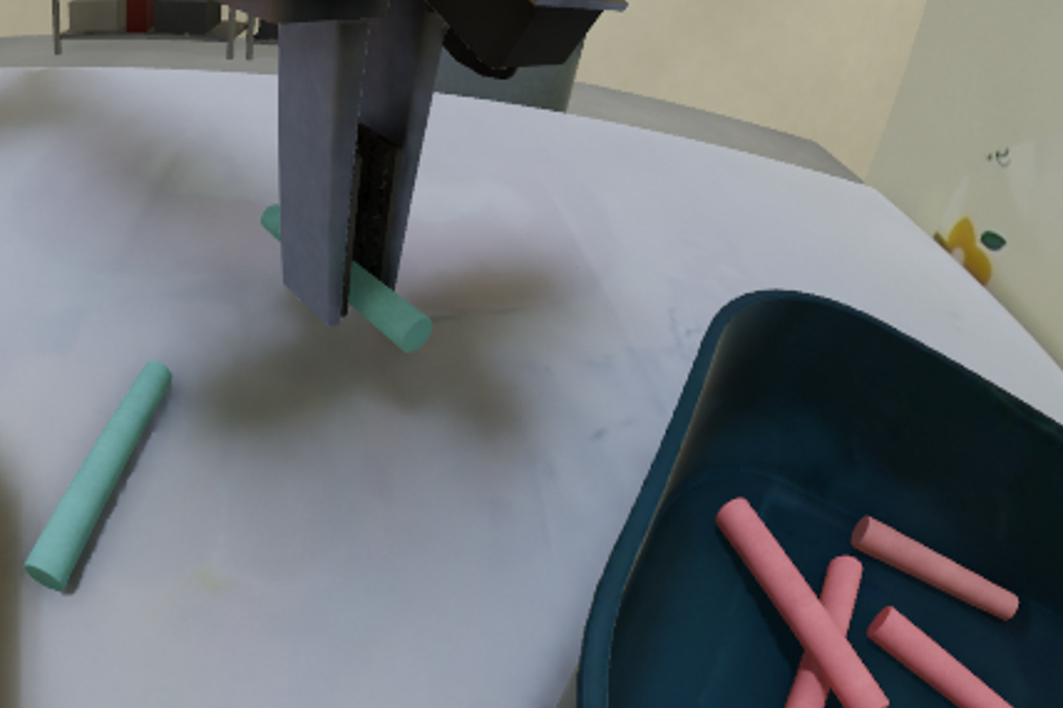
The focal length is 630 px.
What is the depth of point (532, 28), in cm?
9.6
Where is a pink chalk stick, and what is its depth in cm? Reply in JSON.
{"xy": [987, 599], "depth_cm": 13.5}
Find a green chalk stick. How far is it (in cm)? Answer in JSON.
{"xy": [406, 326], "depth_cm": 15.7}
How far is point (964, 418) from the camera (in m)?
0.139
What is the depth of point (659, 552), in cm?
15.1
